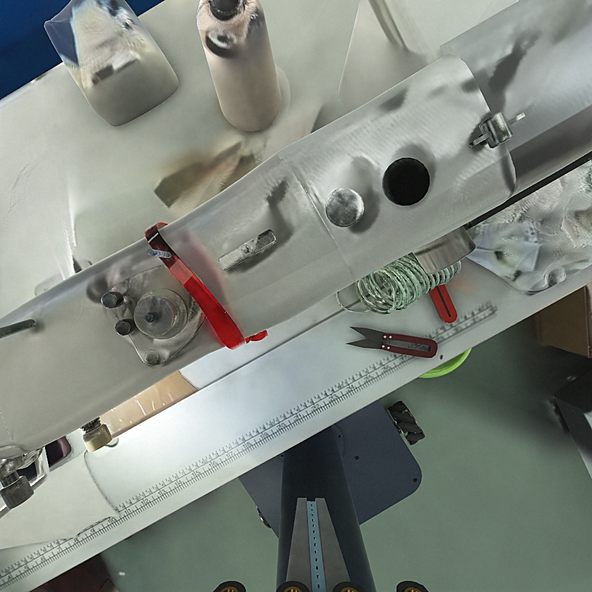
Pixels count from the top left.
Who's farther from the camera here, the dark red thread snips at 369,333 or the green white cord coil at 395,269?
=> the dark red thread snips
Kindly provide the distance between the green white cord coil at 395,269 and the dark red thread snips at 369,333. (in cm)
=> 10.7cm
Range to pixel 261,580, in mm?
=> 1243mm
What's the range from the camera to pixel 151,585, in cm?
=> 124.2cm
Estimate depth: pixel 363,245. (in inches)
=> 7.0in
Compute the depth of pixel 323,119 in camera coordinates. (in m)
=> 0.378m
